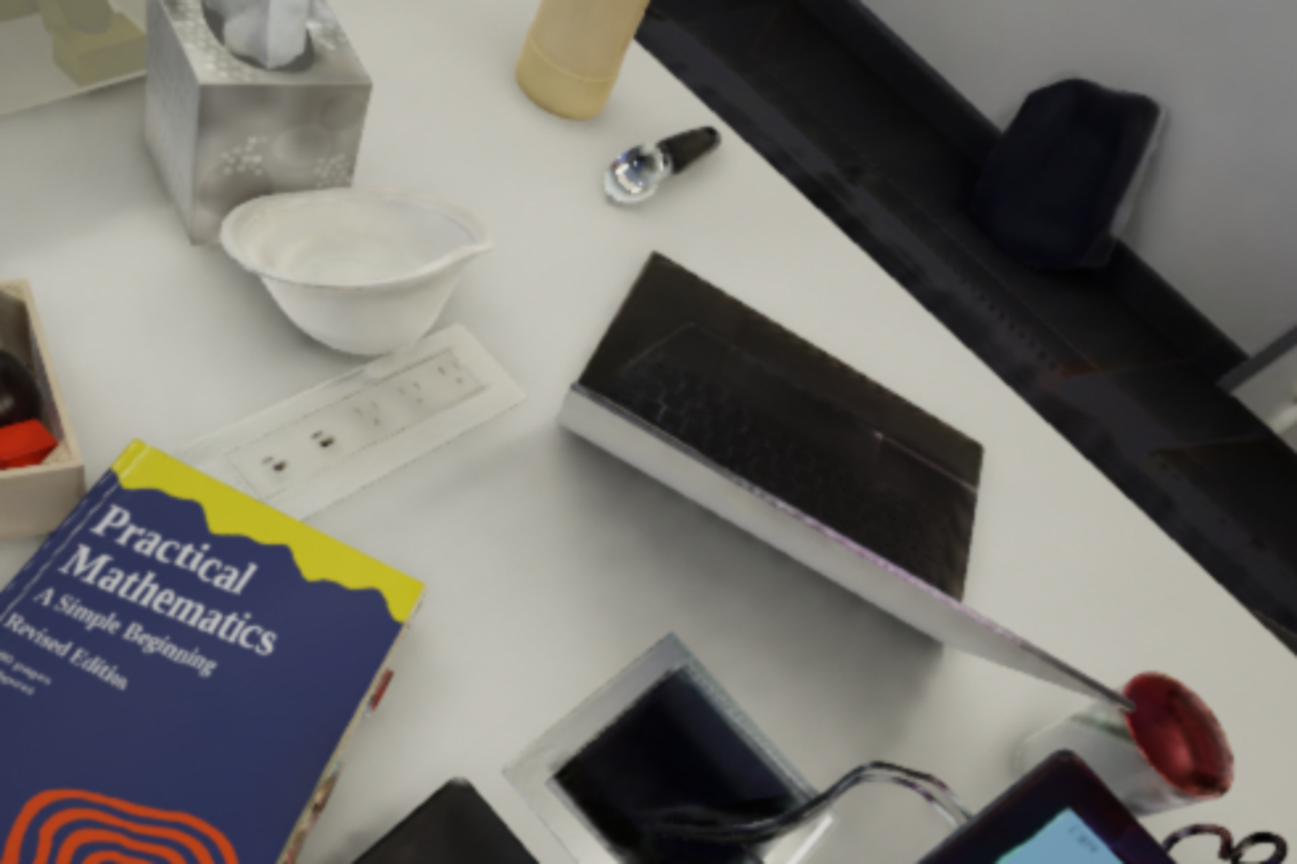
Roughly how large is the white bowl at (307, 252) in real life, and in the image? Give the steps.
Actual span: about 13.3 cm
Edge pixels: (287, 193), (438, 312)
Span in pixels = sqrt((438 - 287)^2 + (312 - 193)^2) = 192 px
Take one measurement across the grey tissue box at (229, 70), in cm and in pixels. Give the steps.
Actual span: about 15.0 cm
Edge pixels: (145, 100), (342, 32)
Span in pixels = sqrt((342 - 145)^2 + (100 - 32)^2) = 208 px
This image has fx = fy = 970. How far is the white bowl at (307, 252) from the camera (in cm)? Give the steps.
Depth = focal length * actual span / span in pixels = 970 * 13.3 / 192 = 67.2 cm
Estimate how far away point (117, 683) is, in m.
0.475
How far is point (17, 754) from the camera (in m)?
0.444
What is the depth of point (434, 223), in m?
0.726
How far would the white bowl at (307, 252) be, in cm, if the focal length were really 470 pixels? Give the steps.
Depth = focal length * actual span / span in pixels = 470 * 13.3 / 192 = 32.6 cm
